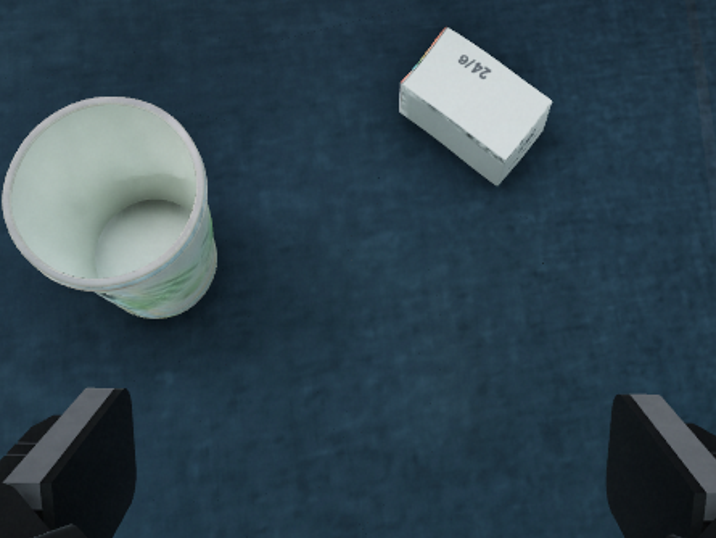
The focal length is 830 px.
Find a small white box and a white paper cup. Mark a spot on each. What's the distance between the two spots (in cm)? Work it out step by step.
Small white box: pixel (444, 84), depth ≈ 36.4 cm
White paper cup: pixel (126, 177), depth ≈ 35.0 cm
Difference across the image ≈ 14.3 cm
Depth difference = 36.4 − 35.0 = 1.4 cm
Total distance = √(difference across the image² + depth difference²) = √(14.3² + 1.4²) = 14.4 cm
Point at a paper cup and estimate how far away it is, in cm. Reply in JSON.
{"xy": [177, 281], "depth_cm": 31.7}
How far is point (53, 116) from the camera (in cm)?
29.9
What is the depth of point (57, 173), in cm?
31.8
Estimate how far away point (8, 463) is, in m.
0.12
